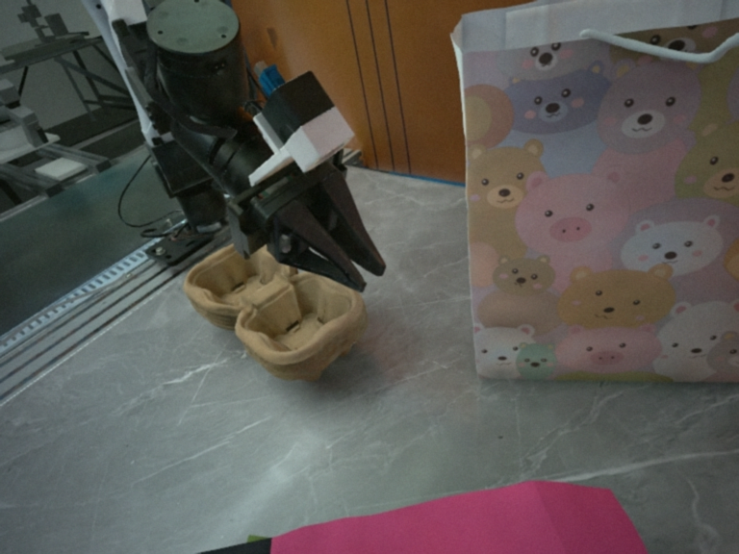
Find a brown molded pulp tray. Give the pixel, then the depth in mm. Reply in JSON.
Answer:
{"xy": [338, 348], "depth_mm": 408}

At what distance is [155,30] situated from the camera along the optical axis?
28.8 cm

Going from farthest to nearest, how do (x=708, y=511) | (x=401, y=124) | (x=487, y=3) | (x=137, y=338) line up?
(x=401, y=124), (x=487, y=3), (x=137, y=338), (x=708, y=511)

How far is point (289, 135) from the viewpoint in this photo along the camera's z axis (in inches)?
10.71

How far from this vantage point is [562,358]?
0.374 m

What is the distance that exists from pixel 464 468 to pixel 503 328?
11.1 cm

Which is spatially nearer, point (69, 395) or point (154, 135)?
point (69, 395)

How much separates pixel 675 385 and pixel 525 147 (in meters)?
0.247

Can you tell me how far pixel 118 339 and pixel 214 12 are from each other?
1.308 feet

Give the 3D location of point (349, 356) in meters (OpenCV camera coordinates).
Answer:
(-0.020, 0.079, 0.459)

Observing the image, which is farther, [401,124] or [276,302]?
[401,124]

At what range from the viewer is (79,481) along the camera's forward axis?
400mm

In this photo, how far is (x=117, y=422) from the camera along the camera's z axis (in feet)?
1.458

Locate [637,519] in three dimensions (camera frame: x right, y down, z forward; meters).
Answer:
(0.175, 0.159, 0.300)

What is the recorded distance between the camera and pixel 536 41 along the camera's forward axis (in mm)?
337

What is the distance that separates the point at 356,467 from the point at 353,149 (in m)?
0.645

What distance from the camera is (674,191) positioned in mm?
271

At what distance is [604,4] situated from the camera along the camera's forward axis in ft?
1.059
